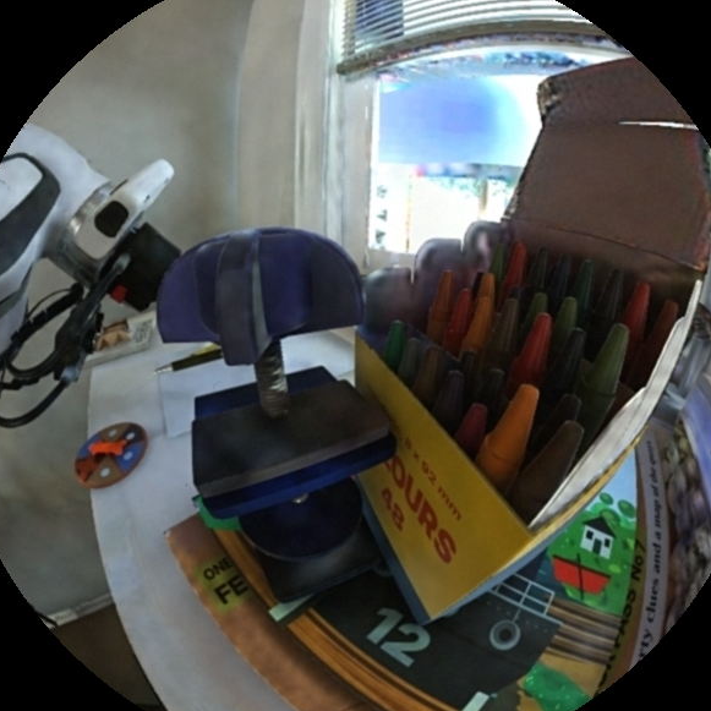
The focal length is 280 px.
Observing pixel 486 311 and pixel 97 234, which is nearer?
pixel 486 311

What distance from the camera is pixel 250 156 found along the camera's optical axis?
0.595 meters

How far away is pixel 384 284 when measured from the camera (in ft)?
0.274

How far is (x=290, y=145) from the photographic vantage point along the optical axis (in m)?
0.483

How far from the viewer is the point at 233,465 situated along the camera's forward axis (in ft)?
0.168

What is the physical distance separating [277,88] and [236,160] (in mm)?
269

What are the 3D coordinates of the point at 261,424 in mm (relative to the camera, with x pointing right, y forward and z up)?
(-23, 64, -16)

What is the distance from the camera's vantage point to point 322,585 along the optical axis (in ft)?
0.267

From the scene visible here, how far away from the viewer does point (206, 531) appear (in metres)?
0.108

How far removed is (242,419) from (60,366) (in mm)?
194

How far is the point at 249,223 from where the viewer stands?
693mm

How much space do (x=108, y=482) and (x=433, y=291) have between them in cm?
29.4

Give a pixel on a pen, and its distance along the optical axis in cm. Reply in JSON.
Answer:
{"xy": [214, 355], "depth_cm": 28.1}

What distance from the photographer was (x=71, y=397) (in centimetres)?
49.7

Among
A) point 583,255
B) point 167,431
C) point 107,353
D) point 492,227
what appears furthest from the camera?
point 107,353

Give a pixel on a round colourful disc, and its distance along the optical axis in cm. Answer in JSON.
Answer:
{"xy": [118, 457], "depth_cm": 19.6}

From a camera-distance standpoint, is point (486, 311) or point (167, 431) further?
point (167, 431)

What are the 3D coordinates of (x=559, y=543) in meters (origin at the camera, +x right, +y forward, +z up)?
(0.097, 0.088, -0.089)

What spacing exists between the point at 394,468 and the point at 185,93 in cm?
96.4
